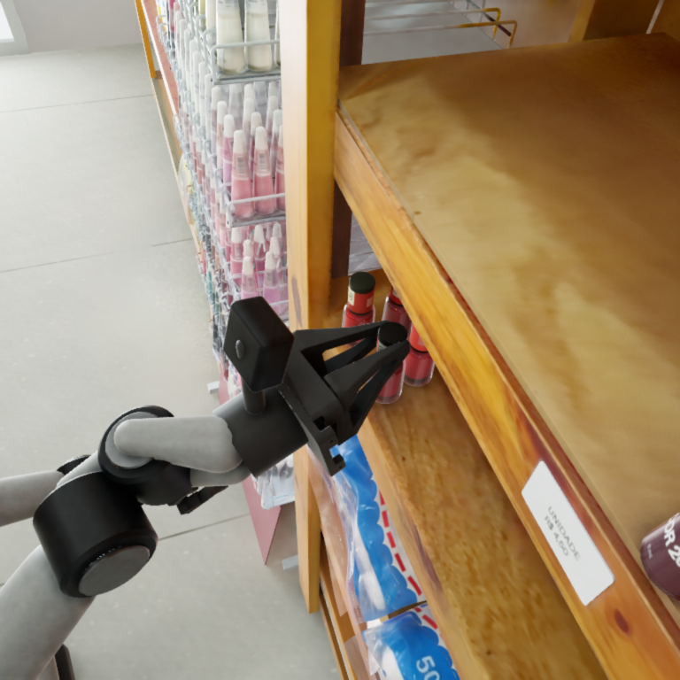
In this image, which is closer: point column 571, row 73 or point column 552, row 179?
Point column 552, row 179.

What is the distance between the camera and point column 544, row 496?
Around 25.1 centimetres.

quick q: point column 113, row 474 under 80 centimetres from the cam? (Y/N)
Y.

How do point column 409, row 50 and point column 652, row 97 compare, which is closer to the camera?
Point column 652, row 97.

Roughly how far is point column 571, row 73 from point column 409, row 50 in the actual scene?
Around 16.2 centimetres.

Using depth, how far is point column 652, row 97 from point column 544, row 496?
Around 33.1 centimetres.

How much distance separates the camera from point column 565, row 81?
Around 44.1 centimetres.

